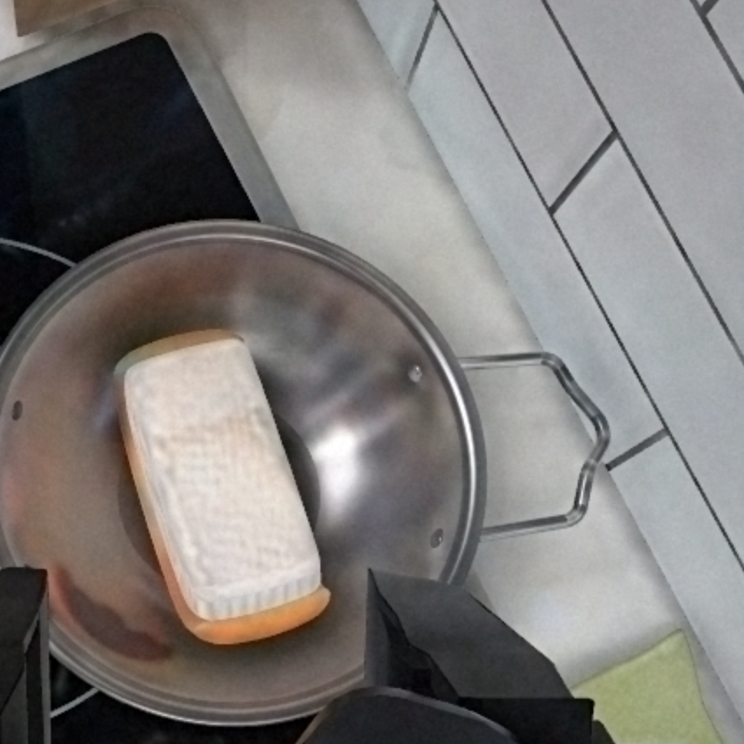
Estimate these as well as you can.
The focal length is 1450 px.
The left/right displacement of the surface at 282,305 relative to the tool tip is 1.5 cm to the right.
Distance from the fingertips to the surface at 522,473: 14.8 cm.
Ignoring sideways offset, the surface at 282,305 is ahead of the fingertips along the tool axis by 12.4 cm.
